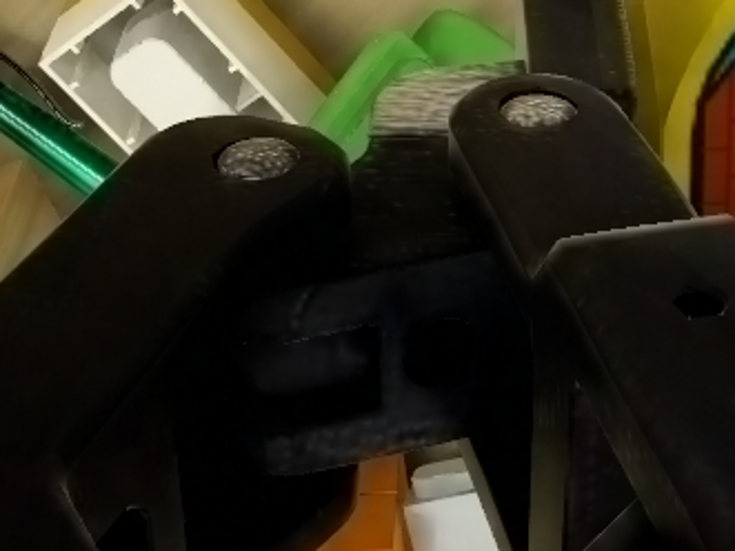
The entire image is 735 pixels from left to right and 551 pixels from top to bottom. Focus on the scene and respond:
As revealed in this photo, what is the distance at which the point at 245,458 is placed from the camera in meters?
0.127

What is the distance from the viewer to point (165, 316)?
0.107m

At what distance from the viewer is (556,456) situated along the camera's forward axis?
10.7 cm

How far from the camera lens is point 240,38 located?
37.6 cm

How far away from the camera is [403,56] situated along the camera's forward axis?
37.1 cm

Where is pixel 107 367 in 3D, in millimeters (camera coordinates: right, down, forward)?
(-14, 5, 103)

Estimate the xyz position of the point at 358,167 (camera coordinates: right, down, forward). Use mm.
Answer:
(-1, -7, 130)

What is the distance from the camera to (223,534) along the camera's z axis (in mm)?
126

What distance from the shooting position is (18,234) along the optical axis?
412 mm

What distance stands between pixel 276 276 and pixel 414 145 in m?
0.021

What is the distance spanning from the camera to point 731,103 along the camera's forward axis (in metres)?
0.148

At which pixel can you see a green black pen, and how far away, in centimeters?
[23,125], 40.1 centimeters
